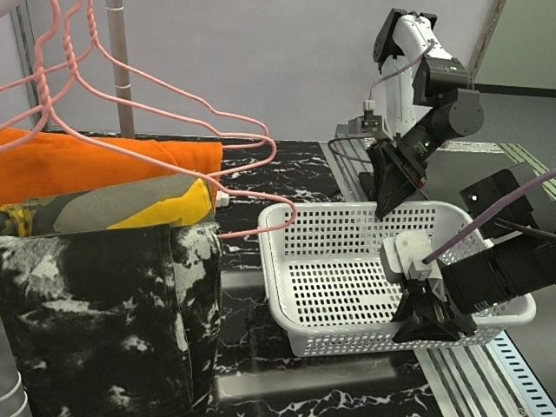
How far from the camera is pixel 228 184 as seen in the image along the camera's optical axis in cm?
95.5

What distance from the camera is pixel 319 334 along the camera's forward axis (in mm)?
519

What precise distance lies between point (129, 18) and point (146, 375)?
2.609 feet

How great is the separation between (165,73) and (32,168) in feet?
1.89

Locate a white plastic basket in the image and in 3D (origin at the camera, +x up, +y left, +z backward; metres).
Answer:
[445, 220], at (-0.020, -0.290, -0.765)

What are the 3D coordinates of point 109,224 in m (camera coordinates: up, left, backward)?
(-0.017, 0.174, -0.454)

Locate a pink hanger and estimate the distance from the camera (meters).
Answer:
(73,72), 0.384 meters

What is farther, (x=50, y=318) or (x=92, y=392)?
(x=92, y=392)

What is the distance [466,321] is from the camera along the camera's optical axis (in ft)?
1.53

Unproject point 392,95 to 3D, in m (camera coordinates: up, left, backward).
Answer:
(0.233, -0.236, -0.914)

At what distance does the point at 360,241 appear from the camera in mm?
764

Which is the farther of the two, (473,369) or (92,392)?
(473,369)

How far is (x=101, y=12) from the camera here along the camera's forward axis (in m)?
0.93

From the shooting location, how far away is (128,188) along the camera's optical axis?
1.539 feet

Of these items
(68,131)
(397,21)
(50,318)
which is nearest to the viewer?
(68,131)

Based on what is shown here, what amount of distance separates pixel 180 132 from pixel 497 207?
2.941ft

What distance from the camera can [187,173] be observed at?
0.38 m

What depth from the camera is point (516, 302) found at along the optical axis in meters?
0.60

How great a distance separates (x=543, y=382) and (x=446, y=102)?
442 millimetres
